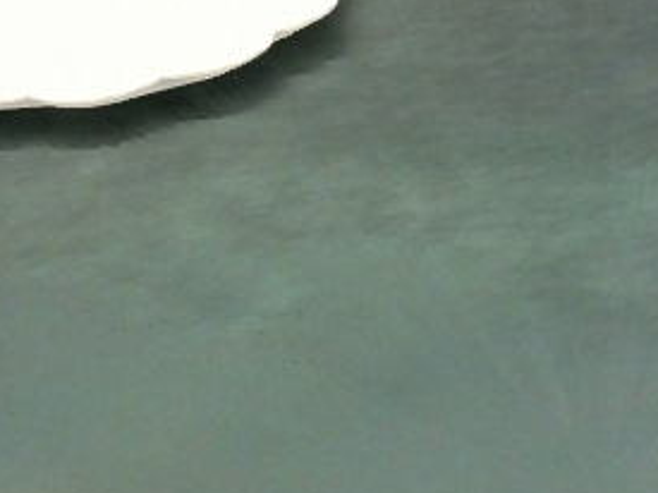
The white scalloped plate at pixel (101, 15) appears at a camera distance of 1.66 m.
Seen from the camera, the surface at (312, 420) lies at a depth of 1.32 m.
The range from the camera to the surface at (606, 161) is 1.46 m.
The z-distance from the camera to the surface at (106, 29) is 1.64 m.
